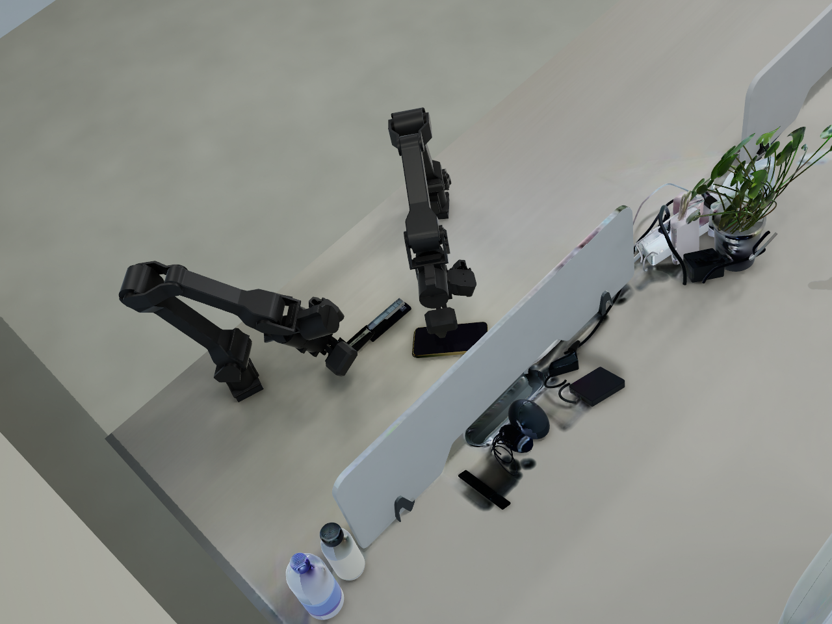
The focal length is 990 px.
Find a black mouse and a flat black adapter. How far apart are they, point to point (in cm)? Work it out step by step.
Black mouse: pixel (527, 424), depth: about 192.2 cm
Flat black adapter: pixel (601, 388), depth: about 194.8 cm
Gap across the image: about 16.4 cm
Depth gap = 194.8 - 192.2 = 2.6 cm
Straight-line distance = sqrt(gap across the image^2 + depth gap^2) = sqrt(16.4^2 + 2.6^2) = 16.6 cm
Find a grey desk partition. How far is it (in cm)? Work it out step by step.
Position in the image: (602, 271)
Edges: (346, 521), (633, 235)
Size in the image = sqrt((633 - 346)^2 + (521 - 235)^2) = 405 px
True size: about 80.6 cm
Distance = focal length * true size / size in the image = 990 * 80.6 / 405 = 197.0 cm
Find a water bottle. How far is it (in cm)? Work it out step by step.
Position in the image: (316, 589)
Edges: (297, 598), (332, 575)
Size in the image = sqrt((332 - 297)^2 + (598 - 575)^2) = 42 px
True size: about 7.2 cm
Distance = focal length * true size / size in the image = 990 * 7.2 / 42 = 169.7 cm
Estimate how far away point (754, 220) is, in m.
1.986
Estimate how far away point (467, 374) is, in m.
1.795
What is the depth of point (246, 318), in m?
1.886
